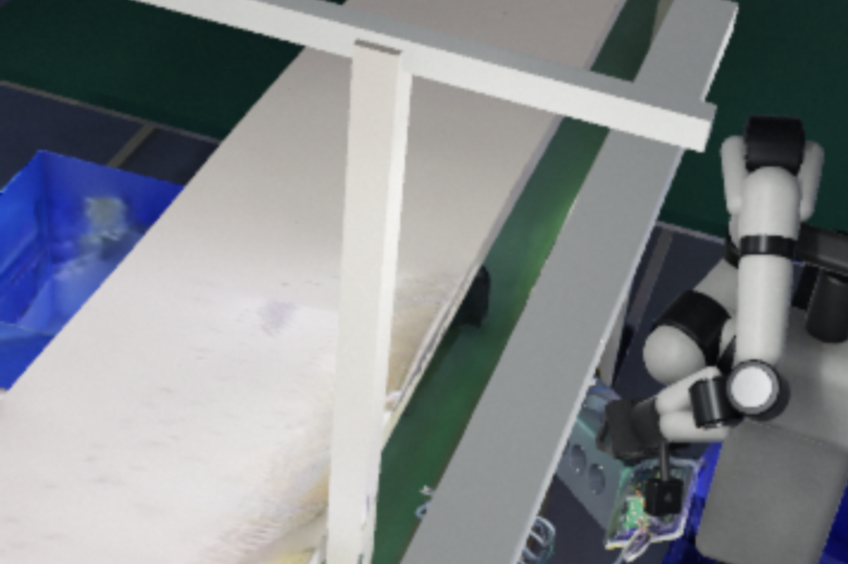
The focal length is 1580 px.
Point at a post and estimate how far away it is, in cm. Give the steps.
Pixel: (370, 336)
Opposite edges: (335, 386), (385, 389)
Span in the image = sqrt((385 - 335)**2 + (389 - 386)**2) = 50 px
Actual span ~ 5.1 cm
Depth = focal length * actual span / span in the image = 1580 * 5.1 / 50 = 161.2 cm
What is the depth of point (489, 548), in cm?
95.5
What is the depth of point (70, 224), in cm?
295.4
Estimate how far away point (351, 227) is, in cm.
145.8
